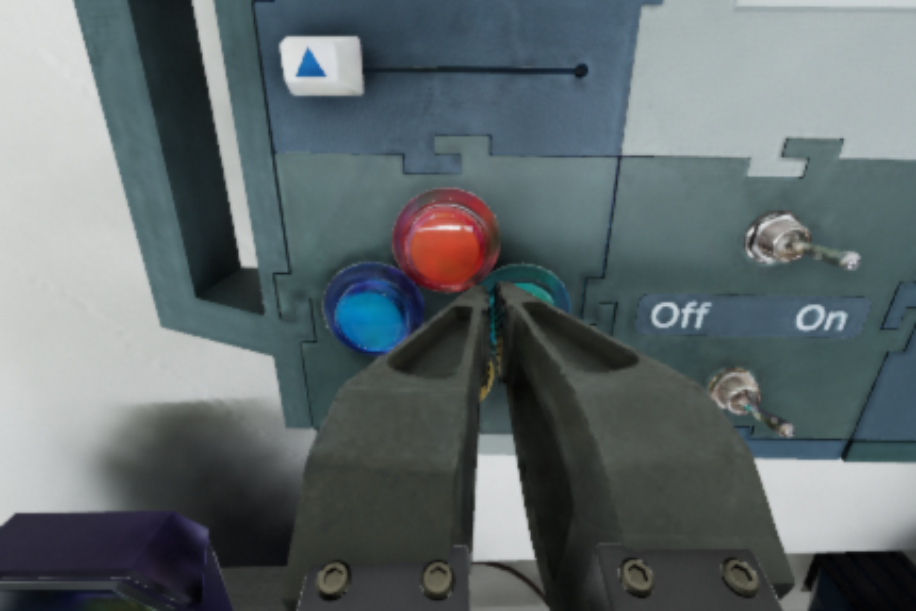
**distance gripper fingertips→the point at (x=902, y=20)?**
~13.1cm

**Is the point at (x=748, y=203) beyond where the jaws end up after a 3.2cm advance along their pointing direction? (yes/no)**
no

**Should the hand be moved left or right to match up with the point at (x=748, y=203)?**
right

